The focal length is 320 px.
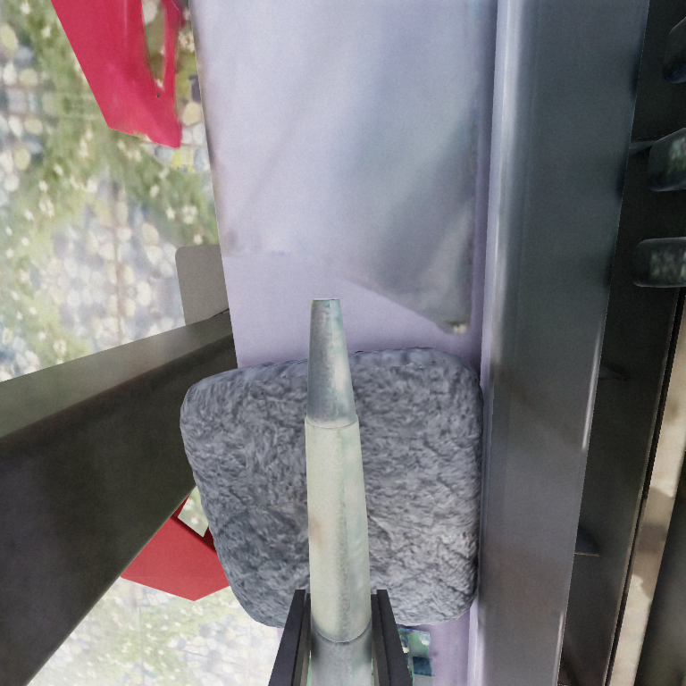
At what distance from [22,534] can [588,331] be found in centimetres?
31.8

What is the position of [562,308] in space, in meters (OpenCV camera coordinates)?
(0.079, -0.012, 0.115)

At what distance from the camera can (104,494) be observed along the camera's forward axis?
251mm

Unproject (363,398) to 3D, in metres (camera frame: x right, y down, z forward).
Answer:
(0.009, 0.026, 0.147)

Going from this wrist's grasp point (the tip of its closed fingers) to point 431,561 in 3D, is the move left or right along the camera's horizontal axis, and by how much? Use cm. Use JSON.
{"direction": "right", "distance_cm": 4.5}

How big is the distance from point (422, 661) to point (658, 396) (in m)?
0.23

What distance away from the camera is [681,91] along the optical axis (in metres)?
0.10

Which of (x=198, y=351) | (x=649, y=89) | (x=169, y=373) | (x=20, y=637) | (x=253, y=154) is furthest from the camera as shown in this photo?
(x=198, y=351)

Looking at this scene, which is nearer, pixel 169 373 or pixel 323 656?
pixel 323 656

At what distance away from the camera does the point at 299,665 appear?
0.10 m

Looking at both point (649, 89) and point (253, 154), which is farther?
point (253, 154)

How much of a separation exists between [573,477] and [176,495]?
358 mm

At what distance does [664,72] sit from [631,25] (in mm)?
17

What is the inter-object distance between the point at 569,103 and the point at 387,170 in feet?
0.24

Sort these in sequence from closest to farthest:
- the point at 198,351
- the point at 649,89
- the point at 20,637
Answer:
the point at 649,89, the point at 20,637, the point at 198,351

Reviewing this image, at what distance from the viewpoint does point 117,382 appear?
289mm

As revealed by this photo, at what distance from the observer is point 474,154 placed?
0.15 meters

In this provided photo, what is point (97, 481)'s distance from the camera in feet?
0.81

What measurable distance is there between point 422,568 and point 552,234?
0.532 ft

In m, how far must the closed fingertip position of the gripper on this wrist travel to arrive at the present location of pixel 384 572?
0.05

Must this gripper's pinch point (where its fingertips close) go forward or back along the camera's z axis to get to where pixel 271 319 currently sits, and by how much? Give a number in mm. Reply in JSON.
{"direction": "forward", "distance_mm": 56}

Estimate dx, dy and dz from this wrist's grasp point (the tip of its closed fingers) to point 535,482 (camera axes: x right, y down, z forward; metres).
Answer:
(0.081, -0.046, 0.009)

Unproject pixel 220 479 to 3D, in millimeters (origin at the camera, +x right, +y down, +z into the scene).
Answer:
(-63, 70, 165)

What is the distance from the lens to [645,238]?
0.388 feet

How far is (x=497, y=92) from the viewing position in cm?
13.0

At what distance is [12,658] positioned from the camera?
0.619ft
